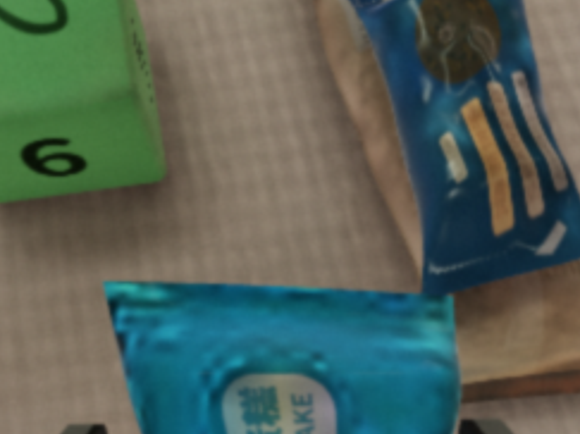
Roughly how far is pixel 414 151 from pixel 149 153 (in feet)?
0.306

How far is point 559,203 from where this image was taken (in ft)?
0.799

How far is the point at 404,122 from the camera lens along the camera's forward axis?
0.826 ft

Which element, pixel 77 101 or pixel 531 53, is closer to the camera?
pixel 77 101

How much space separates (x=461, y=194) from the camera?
0.774ft

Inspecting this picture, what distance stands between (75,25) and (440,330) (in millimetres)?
156

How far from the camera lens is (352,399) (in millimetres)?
136

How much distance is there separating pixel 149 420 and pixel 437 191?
129 millimetres

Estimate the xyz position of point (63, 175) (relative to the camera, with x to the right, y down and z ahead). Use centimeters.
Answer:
(-8.4, -1.5, 27.9)

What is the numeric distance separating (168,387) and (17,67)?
0.141m

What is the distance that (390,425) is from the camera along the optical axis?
0.441 feet

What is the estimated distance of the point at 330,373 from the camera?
13.8 centimetres

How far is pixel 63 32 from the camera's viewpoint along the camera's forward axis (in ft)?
0.792

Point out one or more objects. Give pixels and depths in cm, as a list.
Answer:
- blue snack packet (469, 160): 23.6 cm
- green number cube (63, 89): 23.5 cm

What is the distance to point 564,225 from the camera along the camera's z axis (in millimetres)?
246

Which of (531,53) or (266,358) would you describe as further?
(531,53)

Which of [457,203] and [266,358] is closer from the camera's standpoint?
[266,358]

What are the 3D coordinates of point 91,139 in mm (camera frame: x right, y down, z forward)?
(-67, -26, 256)
